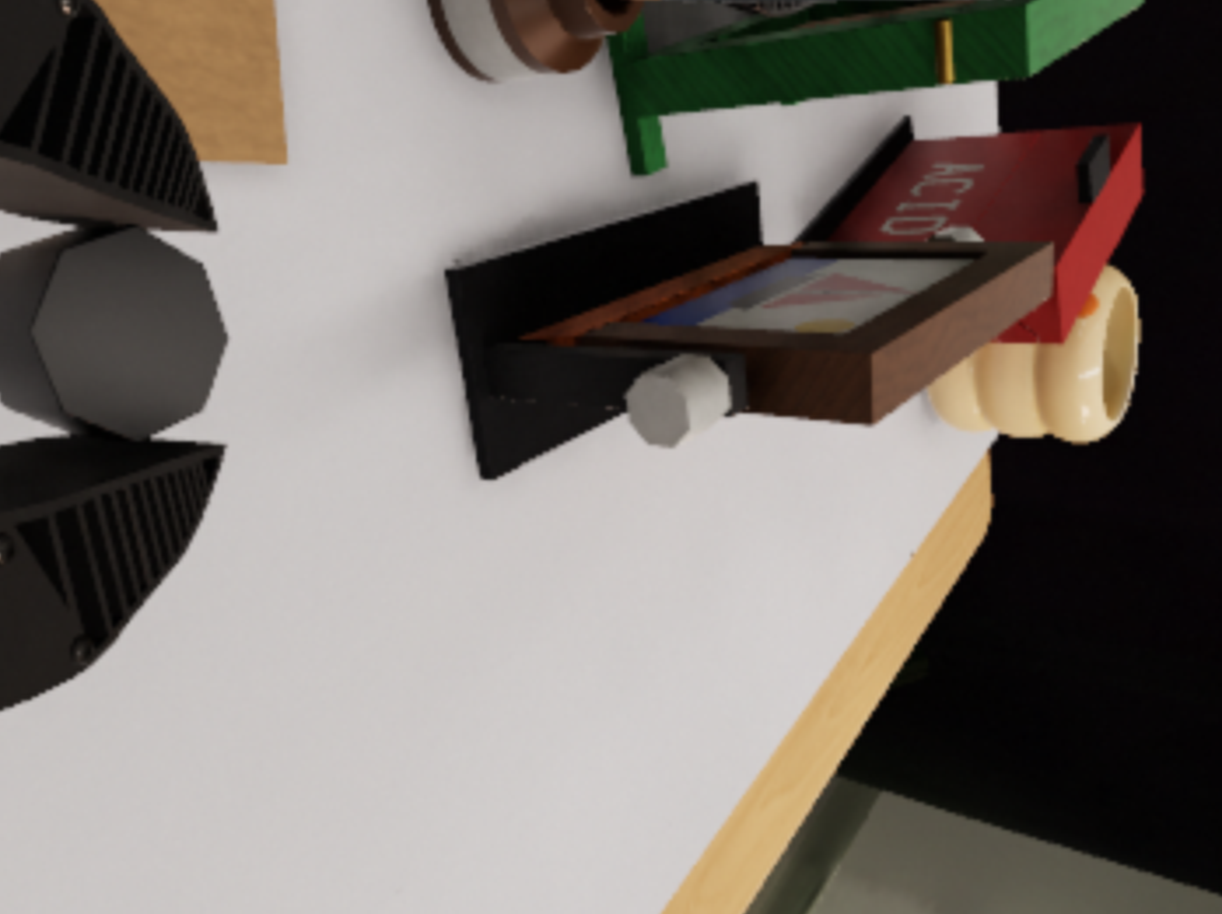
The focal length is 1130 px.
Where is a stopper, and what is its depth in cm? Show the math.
Pixel: (92, 309)
Opposite edges: (61, 429), (142, 228)
Apparent size = sqrt((142 - 61)**2 + (429 - 228)**2) = 217 px
Real size ~ 3.2 cm
Depth = focal length * real size / apparent size = 1130 * 3.2 / 217 = 16.7 cm
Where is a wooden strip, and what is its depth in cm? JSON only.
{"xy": [684, 292], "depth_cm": 39.7}
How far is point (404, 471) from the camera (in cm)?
35.0
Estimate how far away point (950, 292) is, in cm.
34.9
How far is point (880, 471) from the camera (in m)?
0.644
